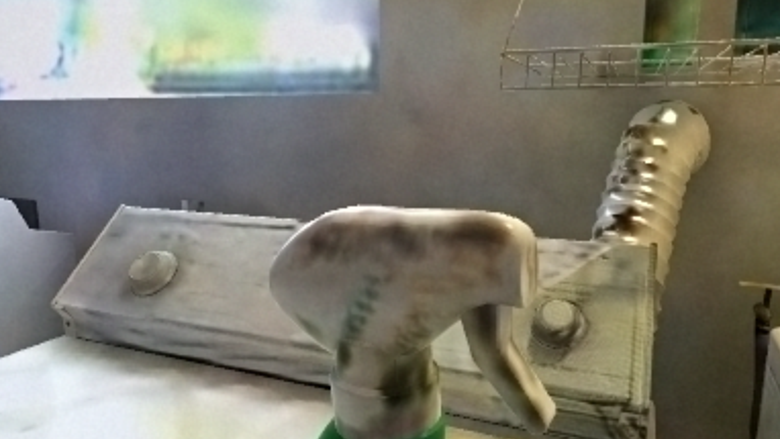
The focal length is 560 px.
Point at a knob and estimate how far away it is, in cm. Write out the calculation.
Pixel: (558, 331)
Edges: (531, 322), (583, 322)
Apparent size = 583 - 531 = 52 px
Real size ≈ 4.8 cm
Depth = focal length * real size / apparent size = 560 * 4.8 / 52 = 51.7 cm
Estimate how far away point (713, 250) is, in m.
0.811
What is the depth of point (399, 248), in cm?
14.9
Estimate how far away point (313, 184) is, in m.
1.035
